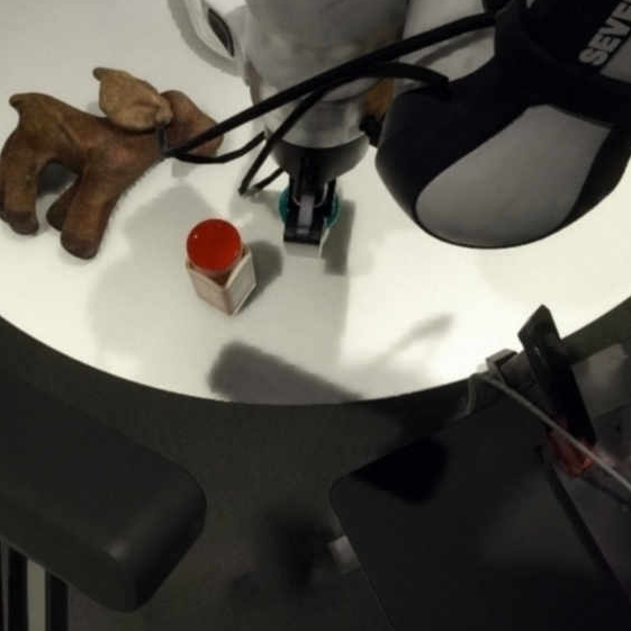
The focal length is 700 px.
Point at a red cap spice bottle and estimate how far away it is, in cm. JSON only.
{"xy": [221, 288], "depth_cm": 57.9}
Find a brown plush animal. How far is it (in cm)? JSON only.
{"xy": [111, 170], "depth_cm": 64.8}
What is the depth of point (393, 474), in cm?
53.2
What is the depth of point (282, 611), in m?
1.295
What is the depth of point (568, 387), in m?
0.485
